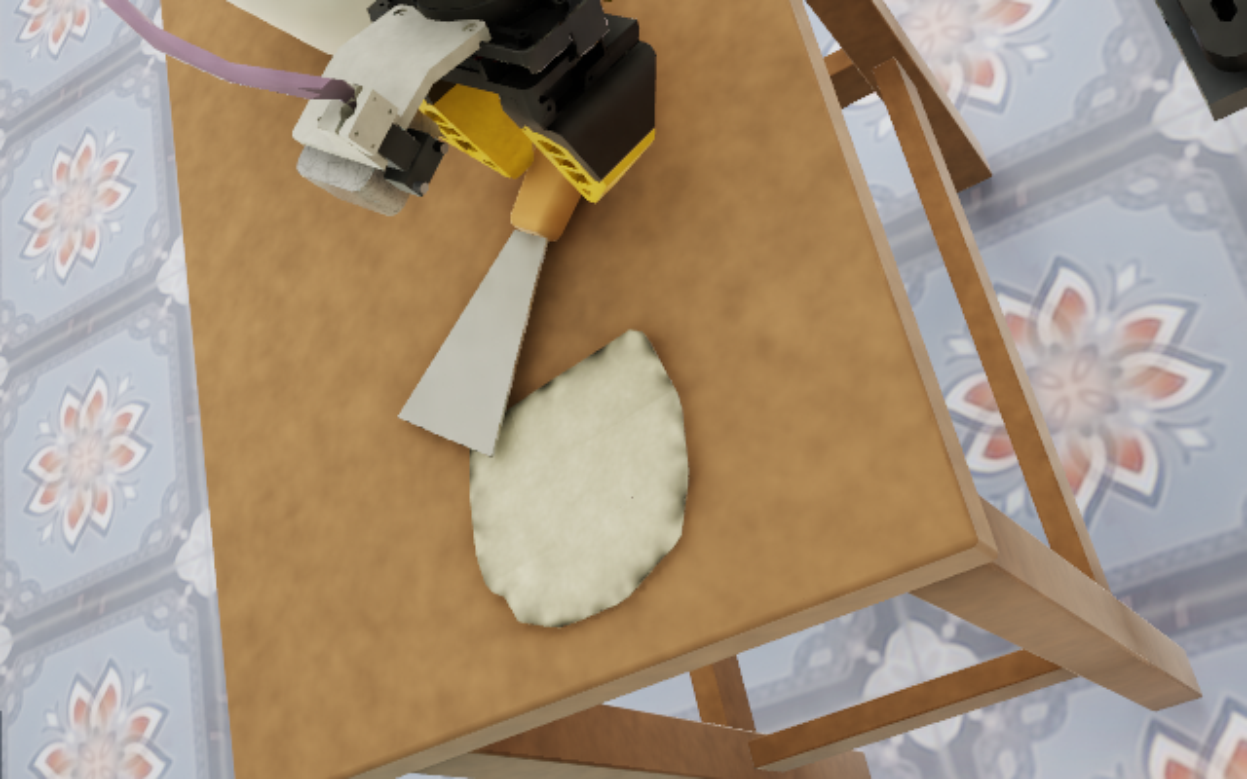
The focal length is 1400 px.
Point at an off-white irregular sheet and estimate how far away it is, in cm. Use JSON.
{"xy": [571, 489], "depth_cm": 58.8}
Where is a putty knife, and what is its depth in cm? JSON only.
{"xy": [449, 388], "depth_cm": 63.1}
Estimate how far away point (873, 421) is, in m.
0.532
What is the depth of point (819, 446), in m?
0.541
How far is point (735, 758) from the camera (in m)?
0.978
